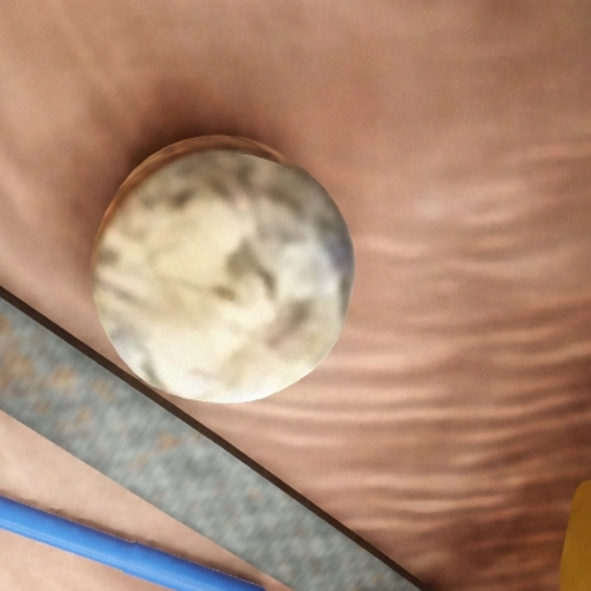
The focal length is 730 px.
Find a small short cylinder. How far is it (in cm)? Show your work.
Location: (200, 285)
Edge pixels: (197, 400), (249, 139)
Size in pixels = √((249 - 197)² + (400 - 139)²) = 266 px
True size ≈ 5.6 cm
Distance from the camera = focal length × true size / size in pixels = 730 × 5.6 / 266 = 15.4 cm
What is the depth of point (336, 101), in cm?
16.9
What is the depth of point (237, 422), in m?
0.197
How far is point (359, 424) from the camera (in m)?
0.202
